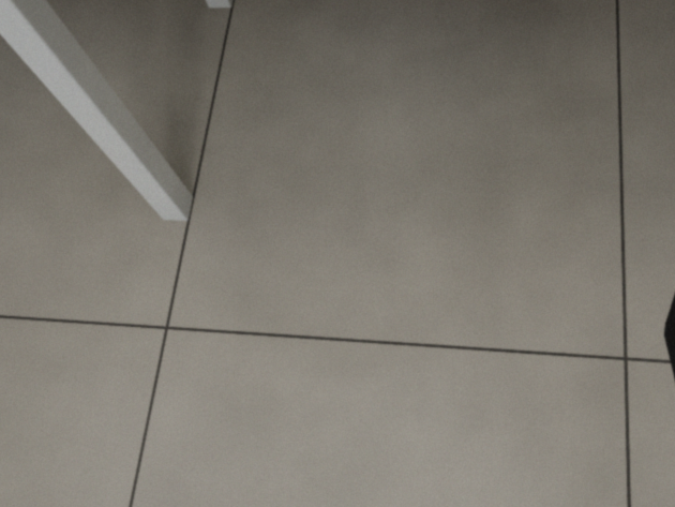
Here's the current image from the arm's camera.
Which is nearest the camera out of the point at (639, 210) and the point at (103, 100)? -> point at (103, 100)
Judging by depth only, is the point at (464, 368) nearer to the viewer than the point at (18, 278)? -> yes
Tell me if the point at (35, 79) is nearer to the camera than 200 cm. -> yes
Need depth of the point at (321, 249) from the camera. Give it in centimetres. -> 106.4
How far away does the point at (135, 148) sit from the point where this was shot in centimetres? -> 93.8
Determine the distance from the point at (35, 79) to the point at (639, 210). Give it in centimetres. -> 95.1
